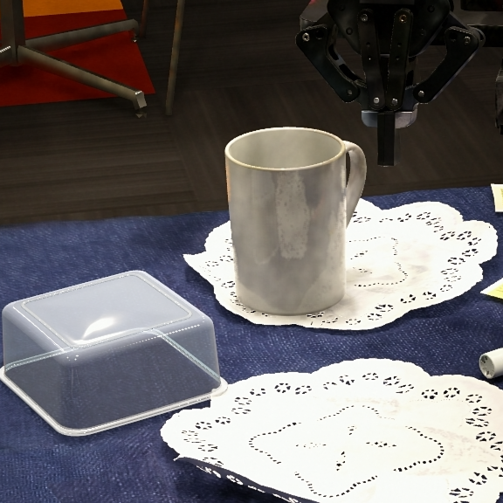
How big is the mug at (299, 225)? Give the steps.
True size ≈ 14.7 cm
Endpoints: (293, 127), (306, 315)
Size in the image = sqrt((306 - 293)^2 + (315 - 127)^2) = 188 px
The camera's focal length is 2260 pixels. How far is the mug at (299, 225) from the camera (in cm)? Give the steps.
Distance = focal length * true size / size in the image = 2260 * 14.7 / 188 = 176.7 cm
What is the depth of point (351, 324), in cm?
169.9
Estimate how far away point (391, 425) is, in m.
1.529
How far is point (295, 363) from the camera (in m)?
1.643
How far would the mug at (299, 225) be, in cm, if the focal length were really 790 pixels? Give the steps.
Distance = focal length * true size / size in the image = 790 * 14.7 / 188 = 61.8 cm
